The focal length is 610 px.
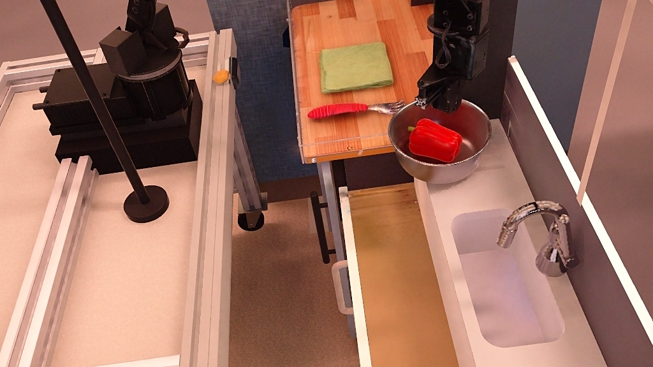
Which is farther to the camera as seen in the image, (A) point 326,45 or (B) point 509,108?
(A) point 326,45

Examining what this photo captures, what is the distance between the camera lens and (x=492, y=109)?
76.1 cm

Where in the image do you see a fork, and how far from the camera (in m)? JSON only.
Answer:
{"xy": [322, 113], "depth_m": 0.831}

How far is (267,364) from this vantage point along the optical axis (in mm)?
1161

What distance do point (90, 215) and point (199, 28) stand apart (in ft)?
4.439

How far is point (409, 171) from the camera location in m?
0.700

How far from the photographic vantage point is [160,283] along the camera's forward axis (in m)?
0.741

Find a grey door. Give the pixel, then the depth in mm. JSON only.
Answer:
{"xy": [332, 206], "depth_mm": 882}

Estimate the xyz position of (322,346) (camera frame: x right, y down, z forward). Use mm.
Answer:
(-7, 313, 1174)

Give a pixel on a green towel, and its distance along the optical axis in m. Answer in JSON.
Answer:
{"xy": [357, 66], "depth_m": 0.905}

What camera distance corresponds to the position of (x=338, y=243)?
94.3cm

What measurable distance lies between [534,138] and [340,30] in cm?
44.3

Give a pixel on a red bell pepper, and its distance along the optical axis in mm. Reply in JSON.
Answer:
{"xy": [426, 138], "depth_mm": 705}

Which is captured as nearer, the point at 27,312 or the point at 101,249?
the point at 27,312

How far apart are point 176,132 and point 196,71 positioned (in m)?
0.220

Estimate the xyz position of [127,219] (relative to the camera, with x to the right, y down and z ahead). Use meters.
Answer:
(-0.268, 0.049, 0.822)

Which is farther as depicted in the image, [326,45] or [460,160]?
[326,45]

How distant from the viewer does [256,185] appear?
51.79 inches

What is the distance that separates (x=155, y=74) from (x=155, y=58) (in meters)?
0.028

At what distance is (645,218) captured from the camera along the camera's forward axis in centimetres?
129.8

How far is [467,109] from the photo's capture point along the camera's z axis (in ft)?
2.390
